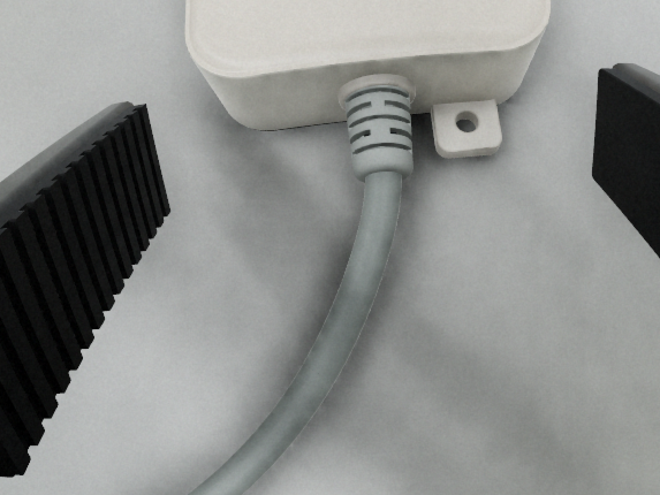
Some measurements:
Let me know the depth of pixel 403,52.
0.10 metres.
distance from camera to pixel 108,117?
0.09 metres.
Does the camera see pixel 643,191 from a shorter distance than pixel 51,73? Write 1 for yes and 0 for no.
1
